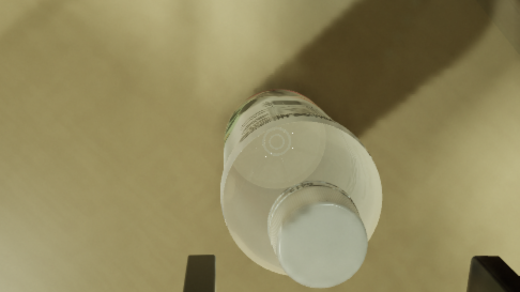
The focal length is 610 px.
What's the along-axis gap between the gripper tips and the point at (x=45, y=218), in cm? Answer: around 22.8 centimetres
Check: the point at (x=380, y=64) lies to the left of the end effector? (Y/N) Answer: N
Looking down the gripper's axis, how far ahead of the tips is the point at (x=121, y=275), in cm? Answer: around 22.6 centimetres
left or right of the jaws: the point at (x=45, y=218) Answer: left
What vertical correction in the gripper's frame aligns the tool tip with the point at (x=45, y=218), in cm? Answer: 6.5 centimetres down
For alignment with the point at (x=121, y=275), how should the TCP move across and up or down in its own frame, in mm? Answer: 105 millimetres left; 106 millimetres down
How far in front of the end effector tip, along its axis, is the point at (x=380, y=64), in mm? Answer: around 233 millimetres
